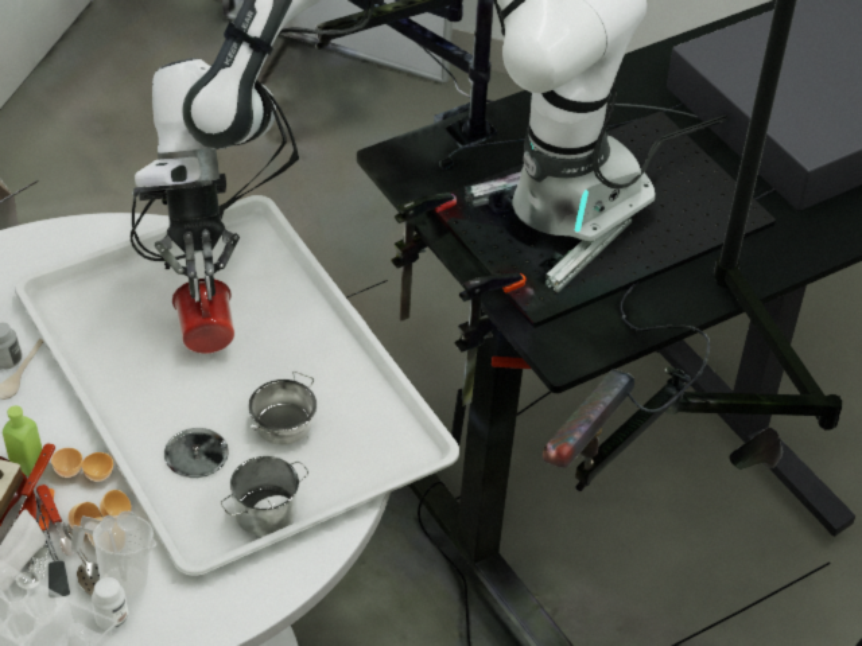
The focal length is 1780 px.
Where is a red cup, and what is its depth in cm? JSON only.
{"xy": [201, 326], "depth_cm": 266.4}
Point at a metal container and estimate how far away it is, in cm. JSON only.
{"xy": [291, 413], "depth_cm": 266.9}
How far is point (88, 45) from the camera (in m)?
4.436
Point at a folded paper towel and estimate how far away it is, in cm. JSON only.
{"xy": [14, 551], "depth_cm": 245.2}
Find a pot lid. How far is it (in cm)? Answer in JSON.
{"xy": [186, 459], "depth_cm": 260.0}
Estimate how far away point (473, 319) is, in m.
2.696
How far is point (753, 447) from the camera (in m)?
2.484
